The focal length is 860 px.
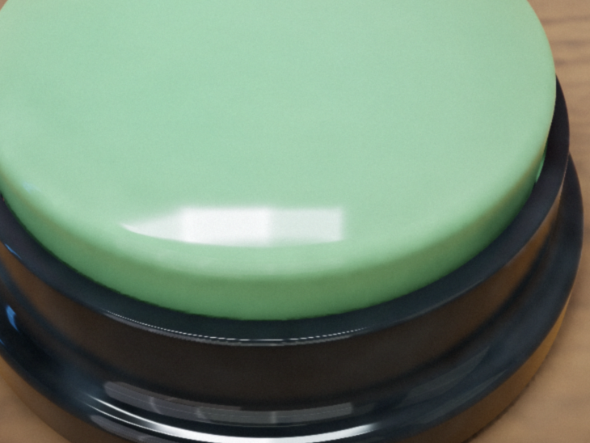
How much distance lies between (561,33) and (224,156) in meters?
0.099

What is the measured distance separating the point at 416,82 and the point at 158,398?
0.045 m

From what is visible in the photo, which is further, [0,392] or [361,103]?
[0,392]

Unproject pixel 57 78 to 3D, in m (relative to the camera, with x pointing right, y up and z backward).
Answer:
(-0.026, 0.016, -0.094)

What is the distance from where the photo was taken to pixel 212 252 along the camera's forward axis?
0.083m

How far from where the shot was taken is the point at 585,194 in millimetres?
135

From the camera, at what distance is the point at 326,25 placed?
0.093 metres

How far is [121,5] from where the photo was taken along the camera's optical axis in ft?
0.319

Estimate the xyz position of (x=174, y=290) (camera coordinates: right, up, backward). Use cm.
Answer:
(-1.2, -0.7, -8.7)

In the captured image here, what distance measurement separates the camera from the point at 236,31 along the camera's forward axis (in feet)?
0.303

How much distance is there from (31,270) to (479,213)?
0.048 meters

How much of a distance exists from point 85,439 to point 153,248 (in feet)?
0.101

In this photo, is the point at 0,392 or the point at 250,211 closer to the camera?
the point at 250,211

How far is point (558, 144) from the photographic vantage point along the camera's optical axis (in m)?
0.105

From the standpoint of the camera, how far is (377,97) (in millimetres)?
89

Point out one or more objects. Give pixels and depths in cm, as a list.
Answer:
- green button (385, 162): 8.7 cm

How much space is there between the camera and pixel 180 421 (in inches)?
3.76
